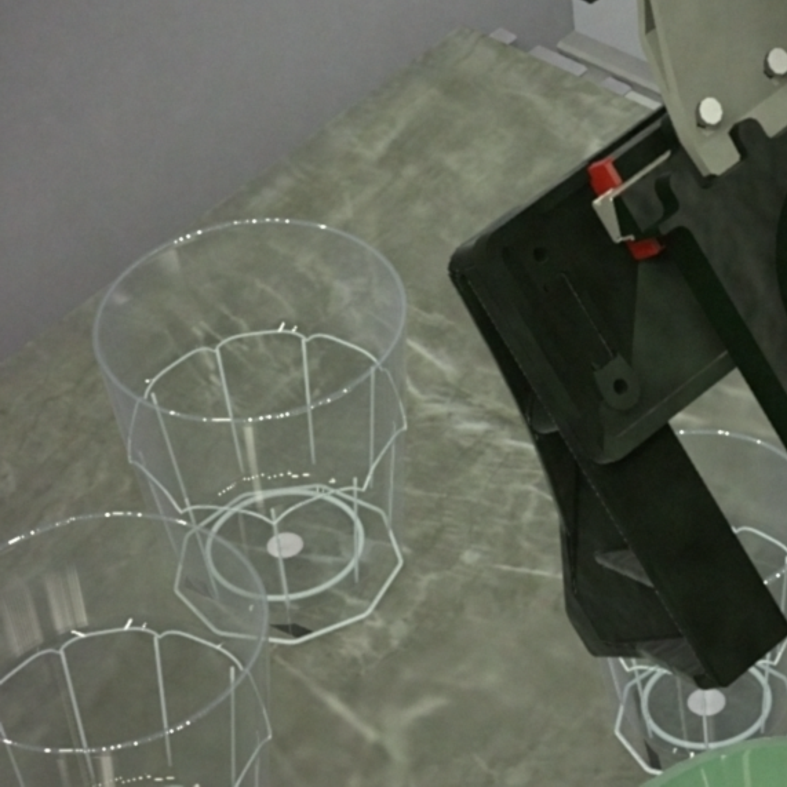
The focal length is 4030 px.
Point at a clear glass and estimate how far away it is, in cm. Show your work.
Position in the image: (254, 328)
Opposite edges: (120, 429), (403, 432)
Span in pixels = sqrt((403 - 120)**2 + (432 - 429)**2) = 283 px
Real span ~ 7.4 cm
Depth = focal length * real span / span in pixels = 4030 * 7.4 / 283 = 105.4 cm
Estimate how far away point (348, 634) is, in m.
1.093
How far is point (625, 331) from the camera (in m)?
0.778
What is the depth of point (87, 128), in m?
1.175
